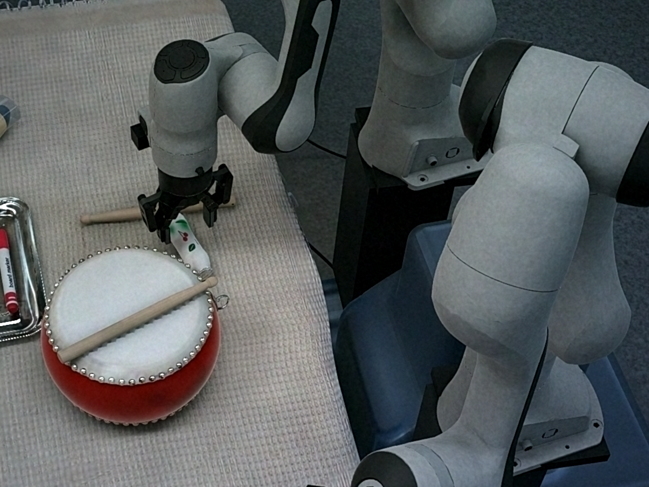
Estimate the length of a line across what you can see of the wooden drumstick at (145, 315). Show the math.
Real size ≈ 23.5 cm
Opposite edges: (59, 358), (218, 279)
Apparent size = sqrt((218 - 59)^2 + (358 - 279)^2) = 178 px
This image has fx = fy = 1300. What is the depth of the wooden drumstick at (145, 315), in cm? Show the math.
Distance = focal length * real size / apparent size = 1300 * 23.5 / 178 = 171.6 cm
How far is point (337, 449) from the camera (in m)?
1.731
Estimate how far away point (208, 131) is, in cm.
167.4
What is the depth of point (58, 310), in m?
1.690
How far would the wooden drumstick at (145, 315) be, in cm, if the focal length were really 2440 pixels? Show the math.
Distance = focal length * real size / apparent size = 2440 * 23.5 / 178 = 322.1 cm
